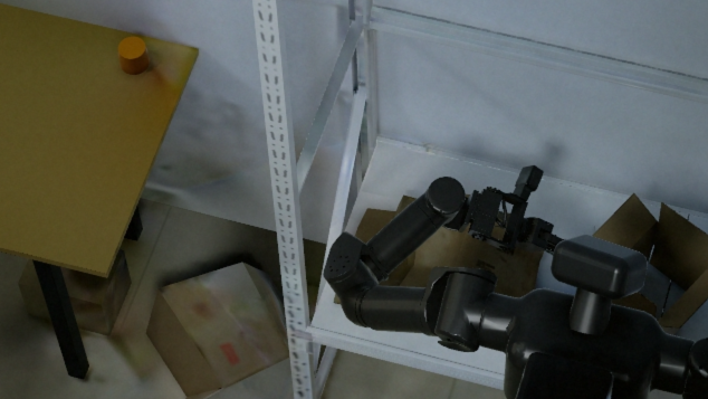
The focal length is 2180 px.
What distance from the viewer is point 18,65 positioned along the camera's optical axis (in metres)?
4.710

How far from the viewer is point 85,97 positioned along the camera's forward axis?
465.9 centimetres

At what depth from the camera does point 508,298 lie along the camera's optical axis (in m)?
3.914

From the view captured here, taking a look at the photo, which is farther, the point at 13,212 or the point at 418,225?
the point at 13,212

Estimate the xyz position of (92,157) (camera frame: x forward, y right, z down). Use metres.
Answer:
(4.577, -0.549, -0.089)

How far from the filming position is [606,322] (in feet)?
12.599

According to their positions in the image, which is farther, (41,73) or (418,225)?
(41,73)

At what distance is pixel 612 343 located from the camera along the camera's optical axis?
382.0 centimetres

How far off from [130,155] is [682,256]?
3.825ft

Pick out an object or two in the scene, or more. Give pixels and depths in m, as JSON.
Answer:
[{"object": "orange tub", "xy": [132, 46], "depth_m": 4.658}, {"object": "brown box", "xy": [213, 325], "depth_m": 4.859}]

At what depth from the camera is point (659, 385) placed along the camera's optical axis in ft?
12.630

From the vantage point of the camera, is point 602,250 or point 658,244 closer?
point 602,250

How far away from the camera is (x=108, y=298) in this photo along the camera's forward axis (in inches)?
199.69

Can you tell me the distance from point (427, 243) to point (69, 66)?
874mm

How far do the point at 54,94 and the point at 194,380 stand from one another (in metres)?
0.749

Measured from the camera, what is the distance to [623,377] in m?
3.788

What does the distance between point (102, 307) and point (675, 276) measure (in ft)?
4.423

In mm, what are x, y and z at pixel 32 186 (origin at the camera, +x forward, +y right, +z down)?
(4544, -668, -28)
